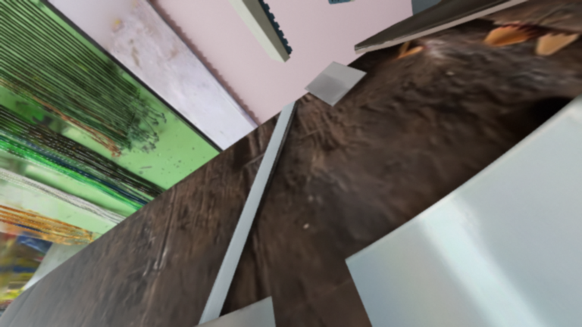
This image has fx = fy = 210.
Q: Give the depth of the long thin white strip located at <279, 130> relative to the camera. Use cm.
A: 14.5
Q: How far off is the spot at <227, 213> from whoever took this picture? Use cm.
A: 12.6
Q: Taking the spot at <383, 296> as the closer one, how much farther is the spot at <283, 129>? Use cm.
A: 7.8
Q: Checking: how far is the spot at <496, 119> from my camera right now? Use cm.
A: 7.8
